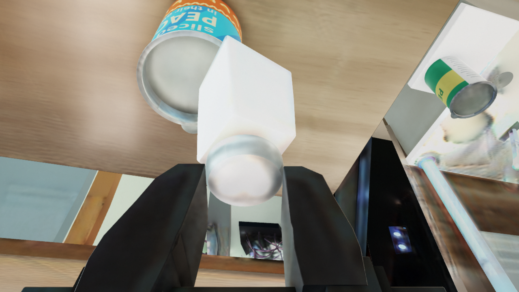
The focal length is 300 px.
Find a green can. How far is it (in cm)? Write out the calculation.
Pixel: (461, 87)
Endpoints: (440, 58), (481, 112)
Apparent size = sqrt((481 - 440)^2 + (112 - 58)^2) = 68 px
Real size ≈ 9.8 cm
Depth = focal length * real size / apparent size = 300 * 9.8 / 68 = 43.2 cm
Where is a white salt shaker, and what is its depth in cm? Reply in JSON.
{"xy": [247, 103], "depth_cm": 10.7}
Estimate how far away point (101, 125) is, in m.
0.306
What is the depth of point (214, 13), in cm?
20.5
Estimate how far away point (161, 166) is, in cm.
34.7
